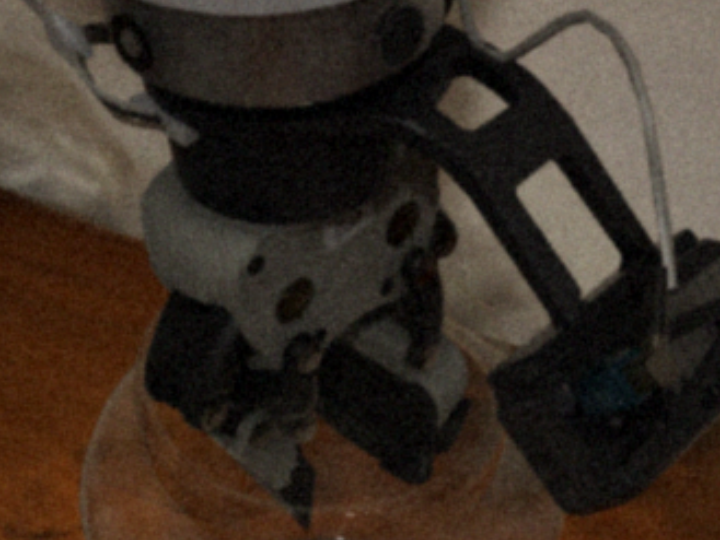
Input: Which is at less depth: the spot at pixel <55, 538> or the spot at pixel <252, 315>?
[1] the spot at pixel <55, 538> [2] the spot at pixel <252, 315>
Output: [2]
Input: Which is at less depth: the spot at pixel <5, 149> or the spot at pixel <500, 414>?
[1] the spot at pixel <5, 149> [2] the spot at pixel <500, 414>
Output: [2]
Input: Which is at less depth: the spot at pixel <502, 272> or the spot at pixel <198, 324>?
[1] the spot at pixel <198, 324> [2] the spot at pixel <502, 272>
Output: [1]
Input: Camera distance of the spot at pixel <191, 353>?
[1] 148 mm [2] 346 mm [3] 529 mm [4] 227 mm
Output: [2]
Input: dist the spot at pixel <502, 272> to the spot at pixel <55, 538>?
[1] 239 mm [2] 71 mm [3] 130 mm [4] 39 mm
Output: [1]
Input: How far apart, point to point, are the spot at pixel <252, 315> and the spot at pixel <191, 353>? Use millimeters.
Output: 24 mm
